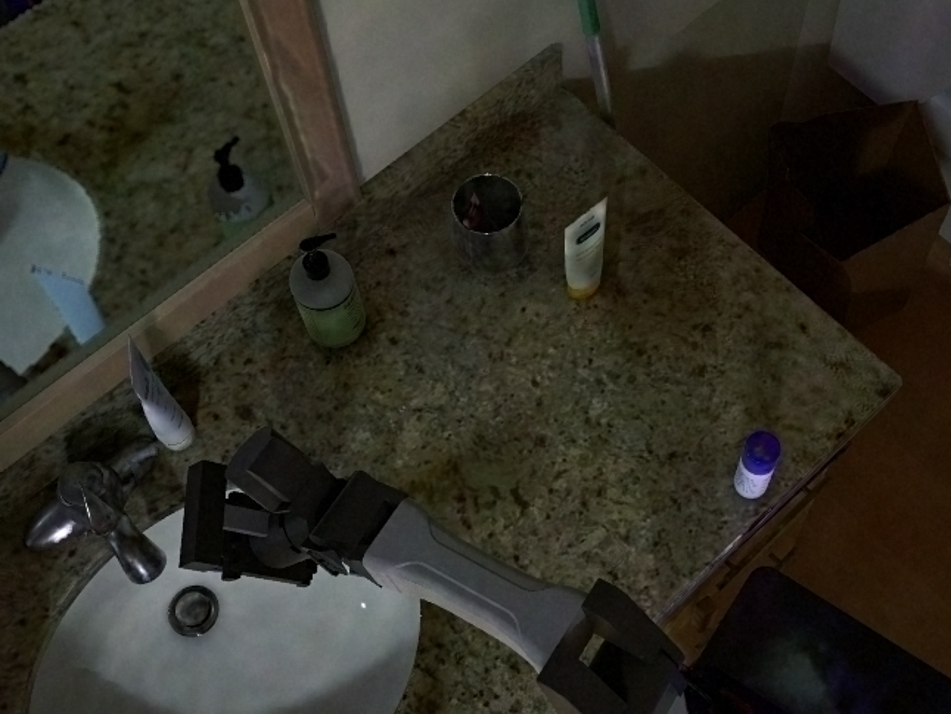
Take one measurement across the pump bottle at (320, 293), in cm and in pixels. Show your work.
True size ≈ 6.4 cm
Endpoints: (296, 301), (355, 282)
Size in the image = √((355 − 296)² + (301 − 282)²) = 62 px
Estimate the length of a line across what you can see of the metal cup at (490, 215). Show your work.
True size ≈ 11.6 cm
Endpoints: (490, 174), (490, 275)
Size in the image = 275 − 174 = 101 px
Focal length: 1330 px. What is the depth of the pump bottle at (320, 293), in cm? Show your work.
Depth = focal length × true size / size in the image = 1330 × 6.4 / 62 = 137.3 cm
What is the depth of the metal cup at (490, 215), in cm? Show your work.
Depth = focal length × true size / size in the image = 1330 × 11.6 / 101 = 152.8 cm
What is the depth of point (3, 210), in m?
1.114
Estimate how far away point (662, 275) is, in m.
1.541
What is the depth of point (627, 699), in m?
1.008
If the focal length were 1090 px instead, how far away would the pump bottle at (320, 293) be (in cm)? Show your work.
Depth = focal length × true size / size in the image = 1090 × 6.4 / 62 = 112.5 cm
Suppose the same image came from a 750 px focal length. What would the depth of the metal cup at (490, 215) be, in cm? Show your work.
Depth = focal length × true size / size in the image = 750 × 11.6 / 101 = 86.1 cm
